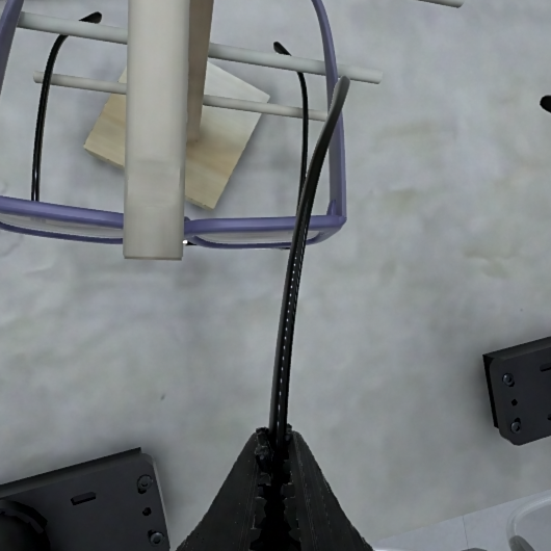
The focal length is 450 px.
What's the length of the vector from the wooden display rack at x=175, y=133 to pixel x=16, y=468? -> 32.7 centimetres
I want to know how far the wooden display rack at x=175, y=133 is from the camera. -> 5.8 centimetres
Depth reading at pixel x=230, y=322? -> 32.8 centimetres
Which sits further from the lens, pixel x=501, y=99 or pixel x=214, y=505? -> pixel x=501, y=99
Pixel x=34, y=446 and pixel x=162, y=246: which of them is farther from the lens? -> pixel x=34, y=446
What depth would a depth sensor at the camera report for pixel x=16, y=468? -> 30.1 centimetres
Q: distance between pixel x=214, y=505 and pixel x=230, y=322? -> 26.5 centimetres
